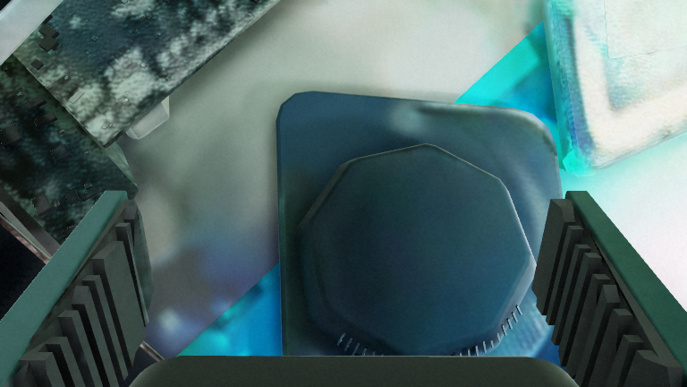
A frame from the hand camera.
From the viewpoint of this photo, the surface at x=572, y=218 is 4in away.
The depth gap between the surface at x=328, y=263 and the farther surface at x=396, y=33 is 3in.
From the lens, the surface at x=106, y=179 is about 10in away.
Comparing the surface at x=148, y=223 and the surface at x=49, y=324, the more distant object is the surface at x=148, y=223.
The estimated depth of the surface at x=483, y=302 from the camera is 9in.
